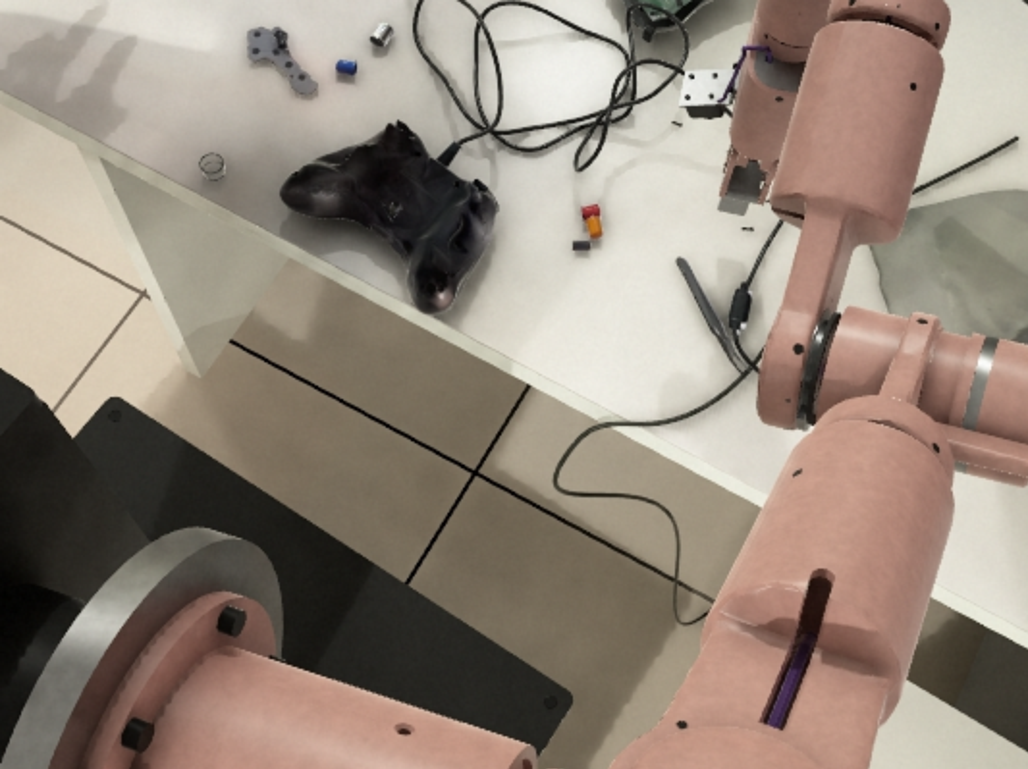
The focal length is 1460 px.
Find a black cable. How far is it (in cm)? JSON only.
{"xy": [687, 43], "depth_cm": 112.7}
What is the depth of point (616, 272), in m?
1.088
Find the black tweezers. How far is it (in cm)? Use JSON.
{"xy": [704, 305], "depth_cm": 107.5}
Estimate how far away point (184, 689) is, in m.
0.489
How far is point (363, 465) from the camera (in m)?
1.821
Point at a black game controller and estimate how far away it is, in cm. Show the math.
Pixel: (431, 245)
Edge pixels: (339, 149), (480, 260)
Span in pixels = √((480 − 339)² + (260 − 149)²) = 179 px
True span ≈ 13.6 cm
Depth = focal length × true span / span in pixels = 1460 × 13.6 / 179 = 110.9 cm
